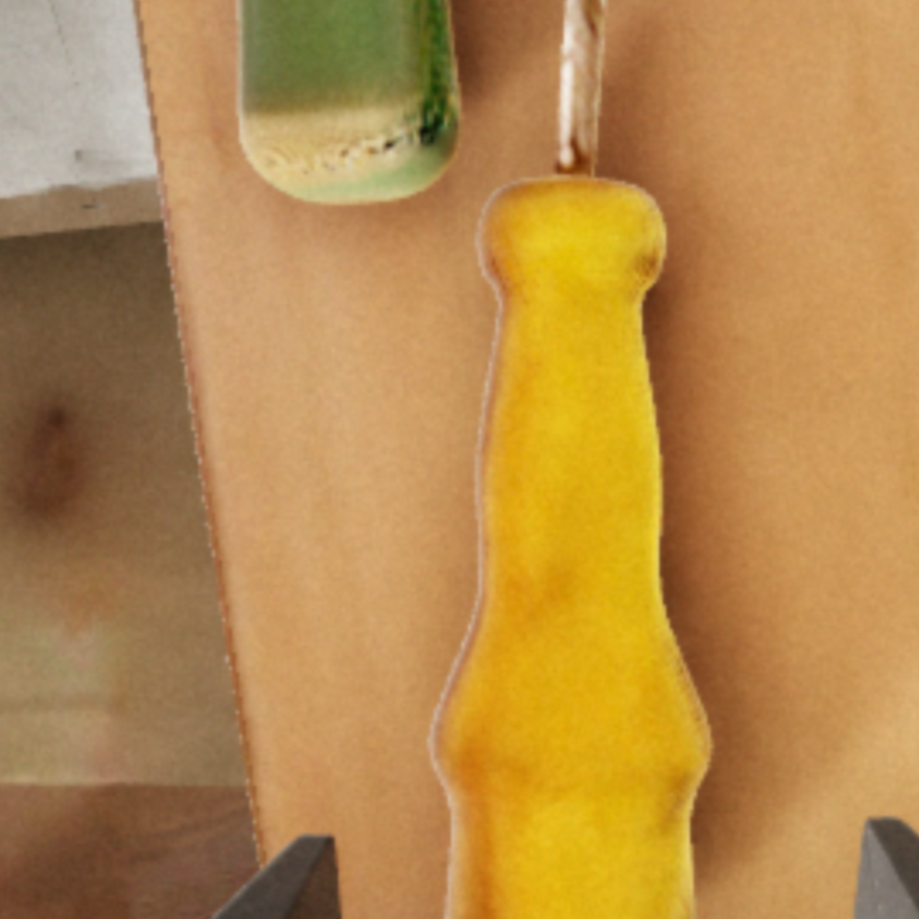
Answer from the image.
[request] In the wrist camera image, what side-to-side and up-down translation aligns the tool tip with the green screwdriver located at [312, 18] in centimetres? Format: JSON Count right and up as positive.
[reply] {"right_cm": -2.6, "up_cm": 6.7}
[request] How long is a straight line from the fingertips to the yellow screwdriver located at [572, 831] in centimetres? Format: JSON
[reply] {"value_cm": 0.7}
[request] how much distance between gripper fingers and the point at [715, 339]
In centimetres, please. Format: JSON
[reply] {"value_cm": 5.7}
[request] fingers -> the point at [339, 432]: lateral, vertical, depth in centimetres? Format: JSON Use signs: + is right and up and forward.
[reply] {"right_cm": -2.8, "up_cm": 2.2, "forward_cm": 4.3}
[request] Left or right of the gripper: the point at [333, 777]? Format: JSON
[reply] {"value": "left"}
